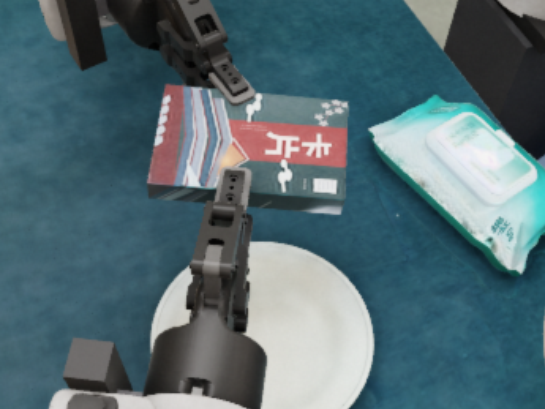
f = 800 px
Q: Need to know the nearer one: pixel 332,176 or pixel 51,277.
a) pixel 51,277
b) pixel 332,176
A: b) pixel 332,176
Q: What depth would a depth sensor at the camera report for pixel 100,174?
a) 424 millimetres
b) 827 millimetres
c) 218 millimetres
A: b) 827 millimetres
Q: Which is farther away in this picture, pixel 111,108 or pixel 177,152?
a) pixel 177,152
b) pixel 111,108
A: b) pixel 111,108
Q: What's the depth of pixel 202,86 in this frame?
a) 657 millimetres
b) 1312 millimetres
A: a) 657 millimetres
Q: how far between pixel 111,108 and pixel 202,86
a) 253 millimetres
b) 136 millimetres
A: a) 253 millimetres
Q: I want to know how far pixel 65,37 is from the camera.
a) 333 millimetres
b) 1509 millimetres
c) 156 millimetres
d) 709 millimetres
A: d) 709 millimetres
